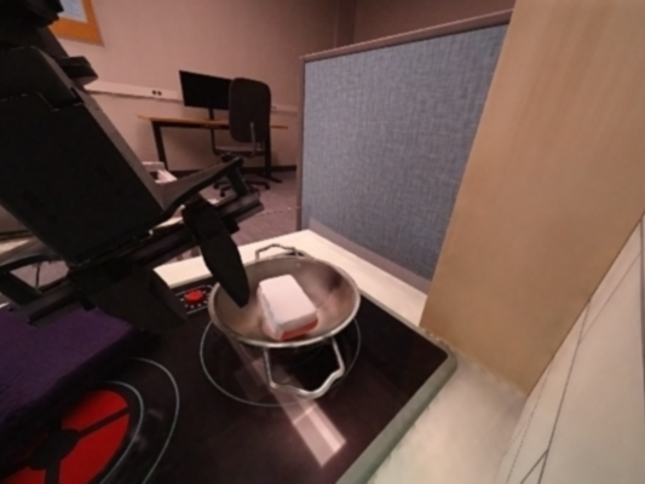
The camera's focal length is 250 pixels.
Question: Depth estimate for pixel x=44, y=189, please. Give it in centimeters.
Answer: 6.5 cm.

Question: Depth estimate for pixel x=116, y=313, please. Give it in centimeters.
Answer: 10.3 cm.

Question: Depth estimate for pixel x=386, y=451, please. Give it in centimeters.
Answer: 11.4 cm.

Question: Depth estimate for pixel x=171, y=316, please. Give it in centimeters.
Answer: 11.9 cm.

